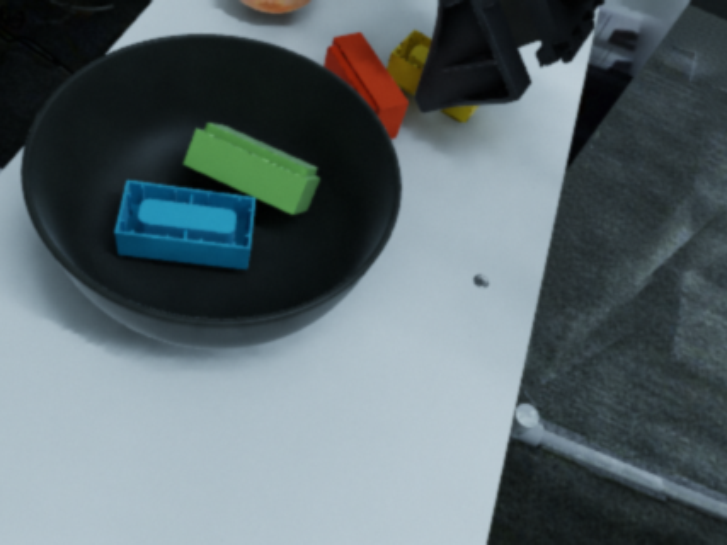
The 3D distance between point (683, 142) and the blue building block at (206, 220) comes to 1546 mm.
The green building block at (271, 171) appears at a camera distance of 326 mm.
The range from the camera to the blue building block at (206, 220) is 317 mm.
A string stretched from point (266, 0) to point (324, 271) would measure 196 mm.
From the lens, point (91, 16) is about 1401 mm away.
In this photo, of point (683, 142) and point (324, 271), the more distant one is point (683, 142).
